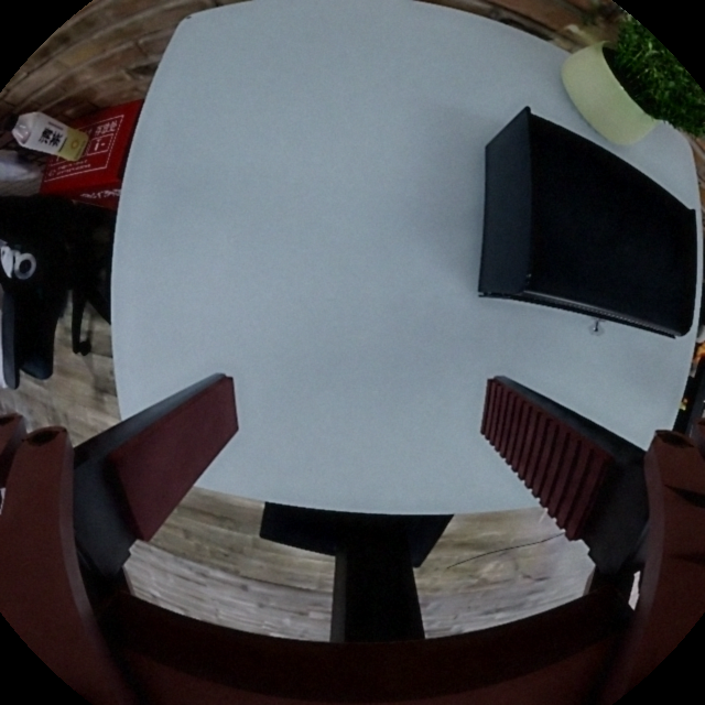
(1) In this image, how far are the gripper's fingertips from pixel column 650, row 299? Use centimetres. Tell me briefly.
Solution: Close to 28.2 centimetres.
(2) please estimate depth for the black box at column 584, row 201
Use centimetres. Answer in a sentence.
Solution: It's about 16.2 centimetres away.
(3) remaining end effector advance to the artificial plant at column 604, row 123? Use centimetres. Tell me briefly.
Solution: Roughly 11.9 centimetres ahead of the tips.
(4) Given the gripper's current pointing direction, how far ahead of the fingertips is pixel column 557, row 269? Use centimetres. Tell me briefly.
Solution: Approximately 8.0 centimetres.
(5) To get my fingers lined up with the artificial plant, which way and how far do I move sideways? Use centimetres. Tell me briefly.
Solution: Estimate: 27.1 centimetres right.
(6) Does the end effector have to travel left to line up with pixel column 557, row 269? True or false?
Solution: false
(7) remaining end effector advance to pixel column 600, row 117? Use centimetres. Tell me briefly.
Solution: Around 11.5 centimetres forward.
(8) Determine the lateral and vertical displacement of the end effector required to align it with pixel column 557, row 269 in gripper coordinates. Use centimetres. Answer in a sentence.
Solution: To line the gripper up with pixel column 557, row 269 in its own frame, it should move 14.1 centimetres right and 6.0 centimetres up.
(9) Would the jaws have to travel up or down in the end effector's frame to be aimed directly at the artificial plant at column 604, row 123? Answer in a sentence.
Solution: To aim directly at the artificial plant at column 604, row 123, the end effector must shift, in its own frame, up.
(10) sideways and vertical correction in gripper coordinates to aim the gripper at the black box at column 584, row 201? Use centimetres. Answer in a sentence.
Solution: Move the gripper 17.4 centimetres right and 11.9 centimetres up.
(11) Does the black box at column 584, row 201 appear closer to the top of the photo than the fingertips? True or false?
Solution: True.
